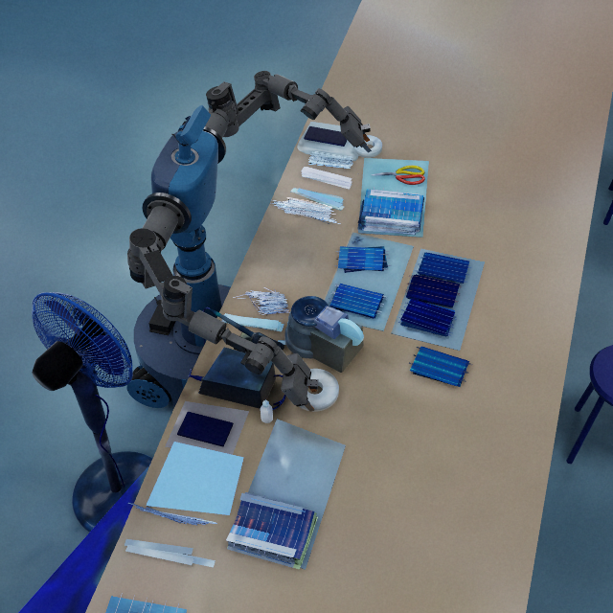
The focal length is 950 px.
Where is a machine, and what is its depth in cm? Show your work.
Location: (323, 324)
Edges: (288, 316), (359, 351)
Apparent size = √((359 − 288)² + (351 − 316)²) = 79 px
Actual size ≈ 26.2 cm
Distance from the camera = focal length × actual size ÷ apparent size = 950 × 26.2 ÷ 79 = 315.1 cm
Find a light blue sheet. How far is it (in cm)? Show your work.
Location: (194, 478)
Edges: (160, 473), (235, 490)
Apparent size = √((235 − 160)² + (490 − 473)²) = 77 px
Actual size ≈ 24.0 cm
Distance from the camera = focal length × actual size ÷ apparent size = 950 × 24.0 ÷ 77 = 296.1 cm
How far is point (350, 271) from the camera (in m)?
3.432
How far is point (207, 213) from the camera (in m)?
3.321
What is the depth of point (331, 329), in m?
3.041
